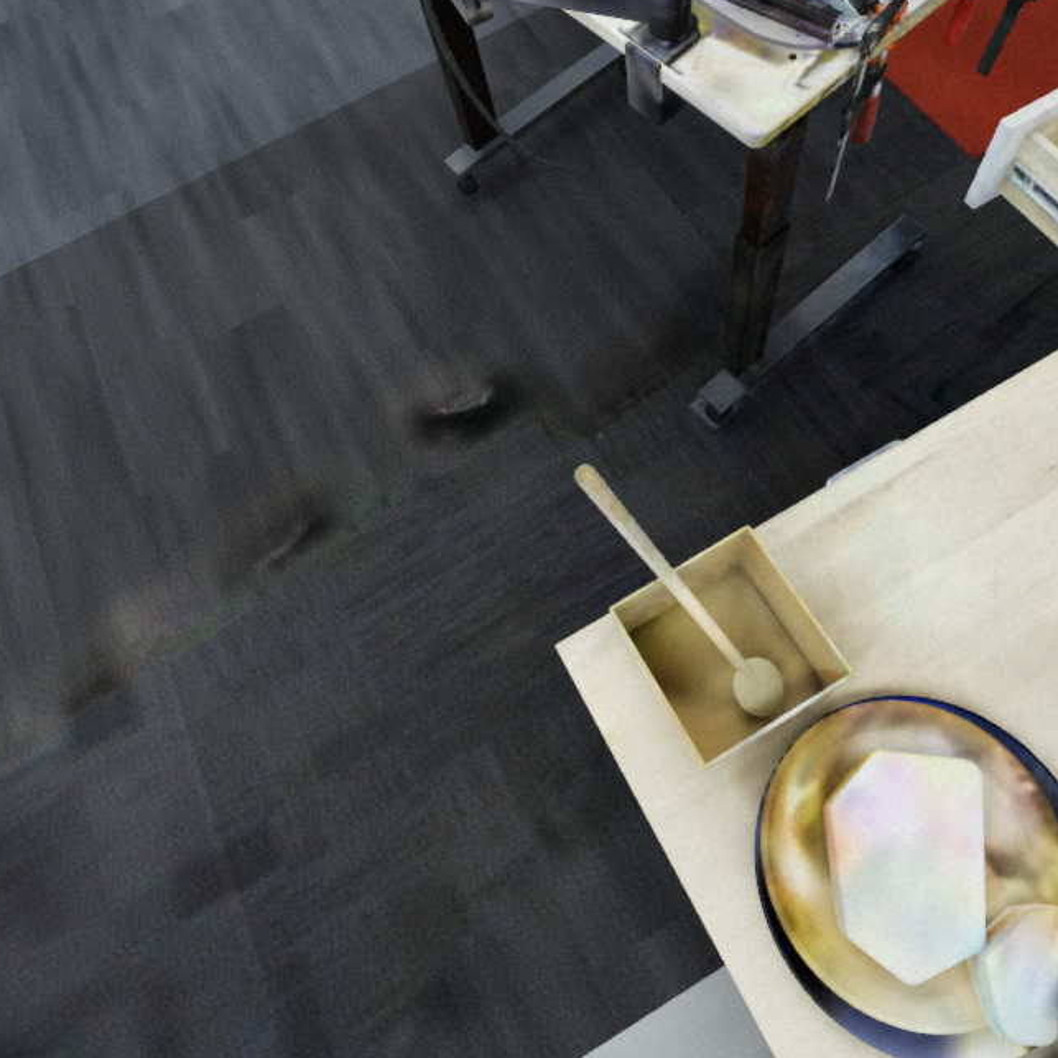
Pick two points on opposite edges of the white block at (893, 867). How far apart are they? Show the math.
Actual span ≈ 10.5 cm
Edges: (831, 869), (983, 866)
Apparent span = √((983 − 831)² + (869 − 866)²) = 152 px
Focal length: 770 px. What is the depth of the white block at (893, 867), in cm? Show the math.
Depth = focal length × actual span ÷ apparent span = 770 × 10.5 ÷ 152 = 53.2 cm
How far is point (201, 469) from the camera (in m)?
1.836
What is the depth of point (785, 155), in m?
1.109
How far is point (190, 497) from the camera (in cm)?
181.0
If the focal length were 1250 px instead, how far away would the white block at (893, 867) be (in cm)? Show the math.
Depth = focal length × actual span ÷ apparent span = 1250 × 10.5 ÷ 152 = 86.3 cm
